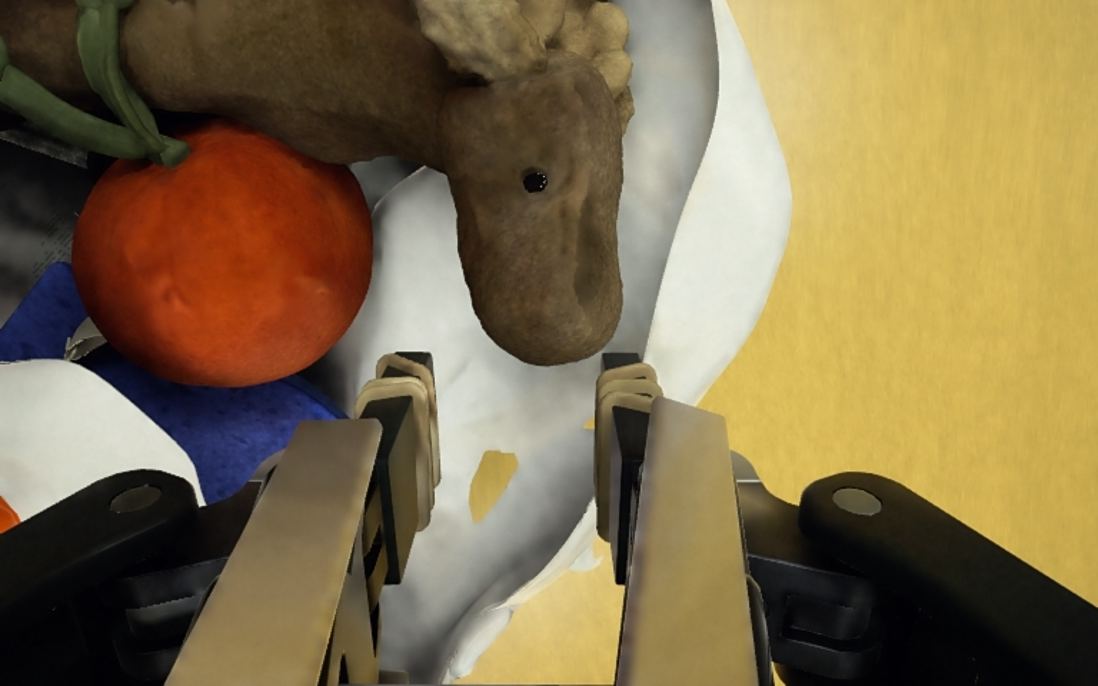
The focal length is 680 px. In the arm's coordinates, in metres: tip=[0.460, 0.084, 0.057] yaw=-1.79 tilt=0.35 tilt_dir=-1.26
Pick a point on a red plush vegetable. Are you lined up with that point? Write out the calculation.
Red plush vegetable: at (243, 287)
Where the gripper would land: (442, 315)
Gap right in the picture ≈ -0.054 m
Gap up in the picture ≈ 0.015 m
Picture right, in the arm's axes = (cos(yaw), sin(yaw)) = (cos(-1.79), sin(-1.79)) = (-0.217, -0.976)
Picture up, in the arm's axes = (-sin(yaw), cos(yaw)) = (0.976, -0.217)
Move = gap right × picture right + gap up × picture up = -0.054 × (-0.217, -0.976) + 0.015 × (0.976, -0.217) = (0.026, 0.049) m
Goal = tip + move = (0.460, 0.084) + (0.026, 0.049) = (0.486, 0.133) m
Length of the move = √(0.026² + 0.049²) = 0.055 m
Lined up (within 0.02 m)? 0.055 ≥ 0.02, so no
